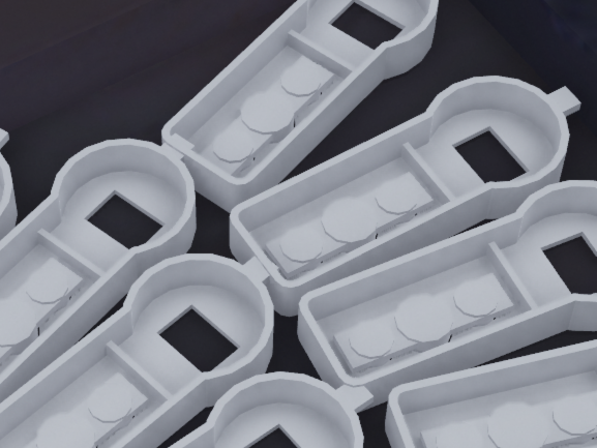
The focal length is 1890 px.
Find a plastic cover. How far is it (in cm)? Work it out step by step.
Position in the image: (79, 265)
Edge pixels: (10, 231), (90, 328)
Apparent span = sqrt((90 - 10)^2 + (328 - 231)^2) = 126 px
True span ≈ 1.9 cm
Depth = focal length * true span / apparent span = 1890 * 1.9 / 126 = 28.5 cm
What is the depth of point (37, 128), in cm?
30.5
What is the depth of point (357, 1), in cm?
31.3
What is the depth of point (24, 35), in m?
0.297
